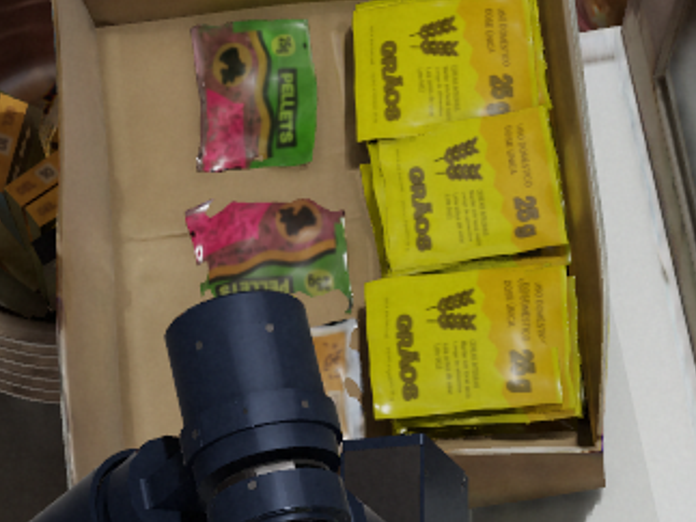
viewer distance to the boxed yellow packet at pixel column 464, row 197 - 2.21 m
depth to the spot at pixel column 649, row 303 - 2.24 m
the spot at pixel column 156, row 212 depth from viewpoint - 2.28 m
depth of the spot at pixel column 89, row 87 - 2.26 m
